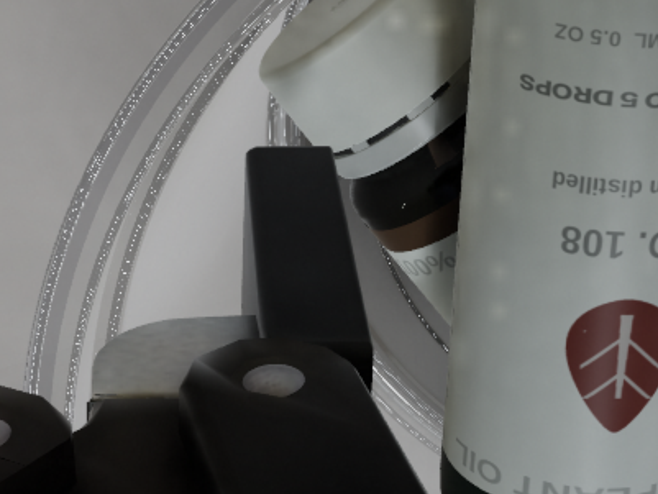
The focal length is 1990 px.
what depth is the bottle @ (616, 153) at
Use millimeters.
roughly 162 mm
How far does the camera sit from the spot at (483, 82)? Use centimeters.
roughly 16.8 cm
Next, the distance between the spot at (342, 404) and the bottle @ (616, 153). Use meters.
roughly 0.049 m
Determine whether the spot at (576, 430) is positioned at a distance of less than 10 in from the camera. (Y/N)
Y
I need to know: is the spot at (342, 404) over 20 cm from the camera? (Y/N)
N
